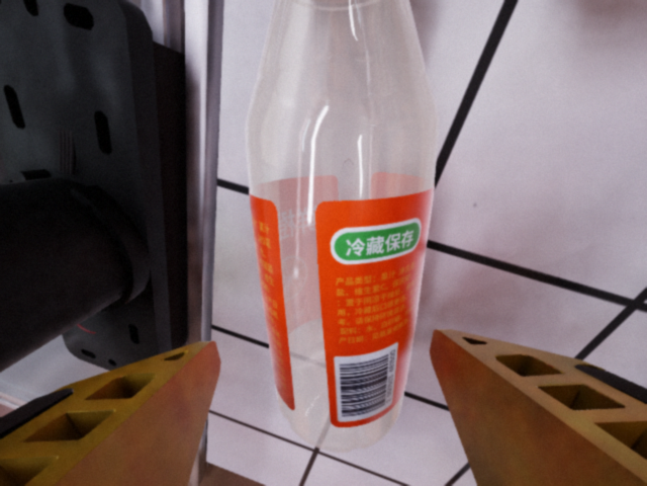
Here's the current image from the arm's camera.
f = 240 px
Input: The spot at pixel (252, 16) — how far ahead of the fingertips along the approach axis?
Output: ~0.050 m
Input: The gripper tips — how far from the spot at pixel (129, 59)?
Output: ~0.119 m
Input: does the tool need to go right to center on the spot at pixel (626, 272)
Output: yes
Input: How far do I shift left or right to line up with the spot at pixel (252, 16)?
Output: 0.025 m left
